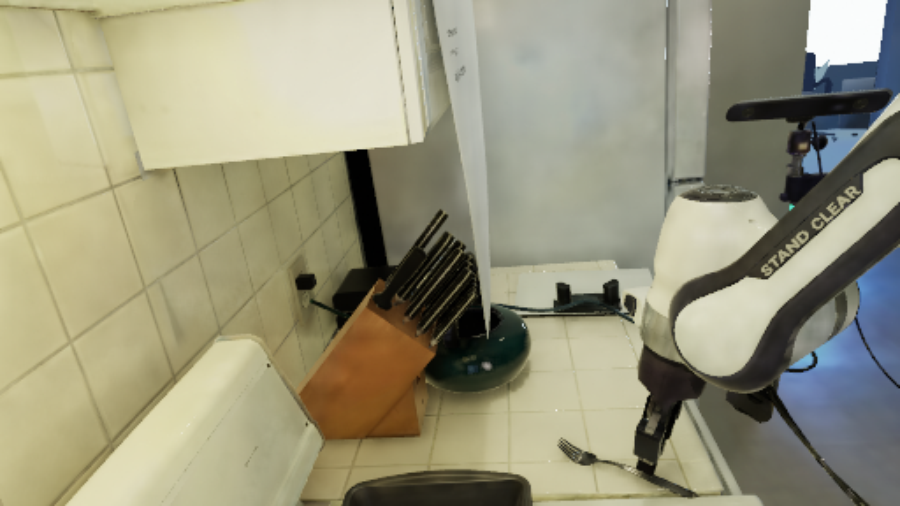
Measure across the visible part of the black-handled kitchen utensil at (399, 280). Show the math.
True span: about 10.5 cm
Opposite edges: (377, 307), (425, 251)
Span in pixels = sqrt((425 - 377)^2 + (307 - 251)^2) = 74 px
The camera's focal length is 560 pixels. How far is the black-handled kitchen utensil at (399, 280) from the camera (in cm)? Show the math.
Depth = focal length * true span / span in pixels = 560 * 10.5 / 74 = 79.5 cm
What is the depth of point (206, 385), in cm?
55.9
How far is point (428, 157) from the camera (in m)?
1.35
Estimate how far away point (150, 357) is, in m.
0.60
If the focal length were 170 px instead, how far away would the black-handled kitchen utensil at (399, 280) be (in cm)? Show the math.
Depth = focal length * true span / span in pixels = 170 * 10.5 / 74 = 24.1 cm
